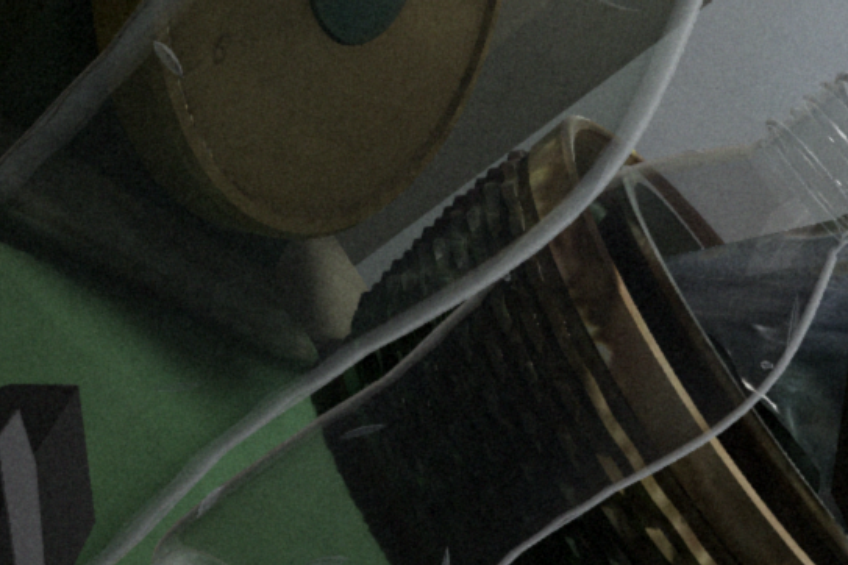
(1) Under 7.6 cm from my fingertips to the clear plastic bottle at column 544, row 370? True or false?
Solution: false
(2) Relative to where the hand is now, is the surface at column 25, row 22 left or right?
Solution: left
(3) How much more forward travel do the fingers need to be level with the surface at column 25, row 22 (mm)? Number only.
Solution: 311
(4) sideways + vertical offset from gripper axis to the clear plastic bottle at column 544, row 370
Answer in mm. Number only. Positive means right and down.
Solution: 16, 65
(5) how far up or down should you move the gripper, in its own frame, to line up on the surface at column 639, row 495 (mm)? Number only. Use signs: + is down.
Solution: 182
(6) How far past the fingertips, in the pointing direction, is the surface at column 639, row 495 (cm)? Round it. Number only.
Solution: 30
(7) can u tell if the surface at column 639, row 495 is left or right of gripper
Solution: right
